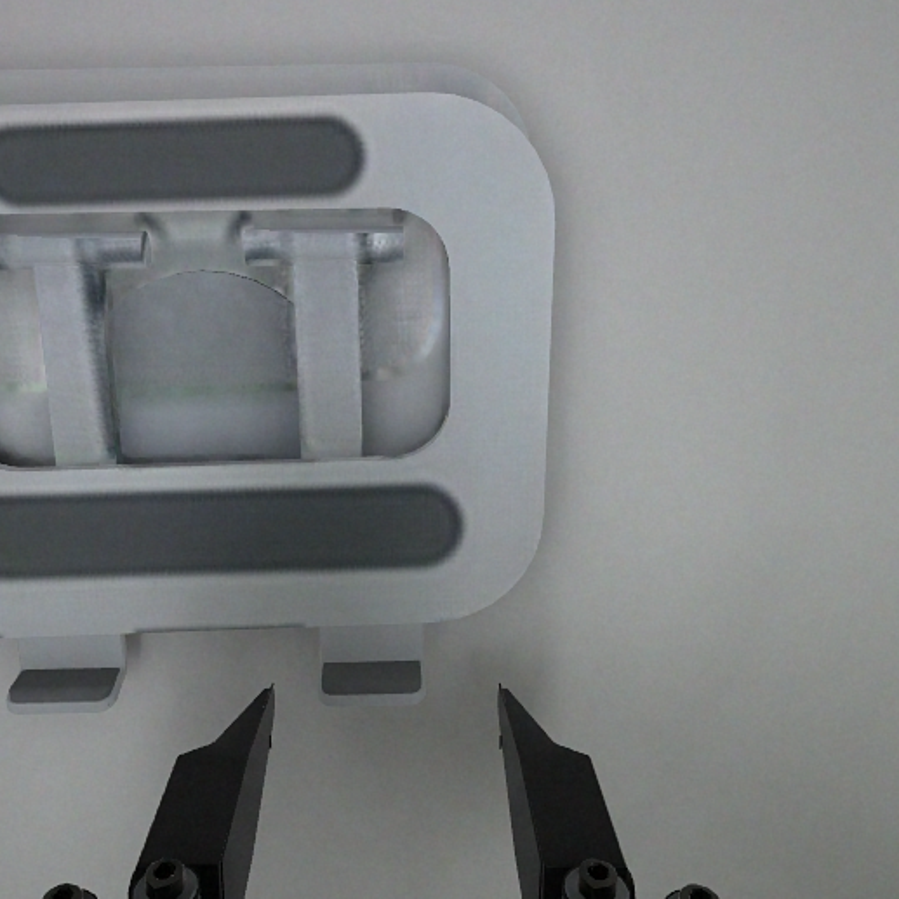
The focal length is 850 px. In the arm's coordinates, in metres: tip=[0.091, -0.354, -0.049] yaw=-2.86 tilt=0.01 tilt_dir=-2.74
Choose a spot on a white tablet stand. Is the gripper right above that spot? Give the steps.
White tablet stand: at (136, 270)
Going straight down, the gripper lands at: (384, 652)
Offset right in the image ≈ -0.055 m
Offset up in the image ≈ 0.089 m
Image right, in the arm's axes = (cos(yaw), sin(yaw)) = (cos(-2.86), sin(-2.86)) = (-0.961, -0.278)
Image up, in the arm's axes = (-sin(yaw), cos(yaw)) = (0.278, -0.961)
Move = offset right × image right + offset up × image up = -0.055 × (-0.961, -0.278) + 0.089 × (0.278, -0.961) = (0.078, -0.070) m
Goal = tip + move = (0.091, -0.354) + (0.078, -0.070) = (0.169, -0.424) m
Length of the move = √(0.078² + (-0.070)²) = 0.105 m
Lined up (within 0.02 m)? 0.105 ≥ 0.02, so no
